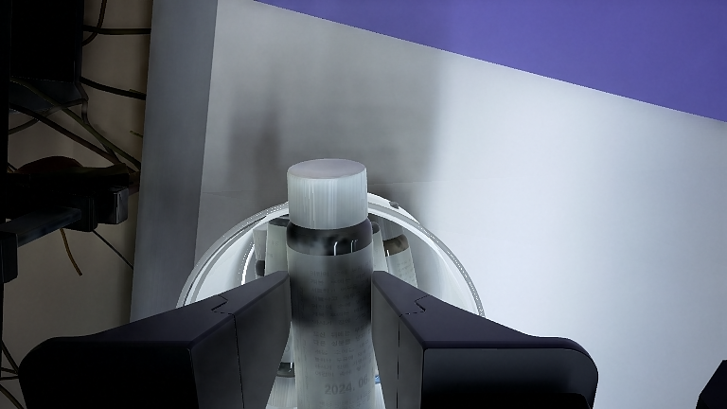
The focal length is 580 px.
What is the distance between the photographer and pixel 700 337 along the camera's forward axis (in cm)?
28.3

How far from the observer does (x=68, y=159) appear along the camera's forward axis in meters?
0.407

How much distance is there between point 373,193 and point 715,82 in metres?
0.163

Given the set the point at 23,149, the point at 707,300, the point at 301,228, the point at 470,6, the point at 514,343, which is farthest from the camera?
the point at 23,149

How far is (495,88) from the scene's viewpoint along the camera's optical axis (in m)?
0.266

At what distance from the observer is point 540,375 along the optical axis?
9.4 centimetres

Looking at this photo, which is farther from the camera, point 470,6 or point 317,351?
point 470,6

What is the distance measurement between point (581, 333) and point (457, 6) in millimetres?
167

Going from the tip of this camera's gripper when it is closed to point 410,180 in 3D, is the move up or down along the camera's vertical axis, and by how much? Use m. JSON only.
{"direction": "up", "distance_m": 0.034}

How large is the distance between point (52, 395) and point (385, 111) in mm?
197

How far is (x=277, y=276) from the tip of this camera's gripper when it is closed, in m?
0.021

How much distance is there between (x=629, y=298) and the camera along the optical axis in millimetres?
281

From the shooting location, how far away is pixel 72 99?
37.46 inches

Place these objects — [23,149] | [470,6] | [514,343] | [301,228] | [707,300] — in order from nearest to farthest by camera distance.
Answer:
1. [514,343]
2. [301,228]
3. [470,6]
4. [707,300]
5. [23,149]

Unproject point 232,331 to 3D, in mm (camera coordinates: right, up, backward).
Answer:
(-25, -25, -112)

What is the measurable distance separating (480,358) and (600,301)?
0.212 meters

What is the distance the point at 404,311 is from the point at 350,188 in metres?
0.041

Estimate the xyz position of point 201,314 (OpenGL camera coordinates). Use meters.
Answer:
(-0.031, -0.021, -0.112)

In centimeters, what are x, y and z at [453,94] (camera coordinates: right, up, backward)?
(4.2, 5.1, -26.6)

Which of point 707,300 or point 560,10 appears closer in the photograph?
point 560,10

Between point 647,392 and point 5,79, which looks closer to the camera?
point 5,79

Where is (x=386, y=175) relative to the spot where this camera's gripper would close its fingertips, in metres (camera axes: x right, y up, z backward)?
(0.018, 0.036, -0.104)

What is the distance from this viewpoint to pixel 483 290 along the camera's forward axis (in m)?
0.280

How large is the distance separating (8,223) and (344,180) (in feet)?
0.639

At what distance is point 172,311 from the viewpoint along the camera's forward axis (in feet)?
0.377

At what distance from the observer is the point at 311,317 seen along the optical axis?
155 mm

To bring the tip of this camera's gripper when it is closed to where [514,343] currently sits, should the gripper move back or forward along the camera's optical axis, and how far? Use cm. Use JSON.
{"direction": "back", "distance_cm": 7.4}
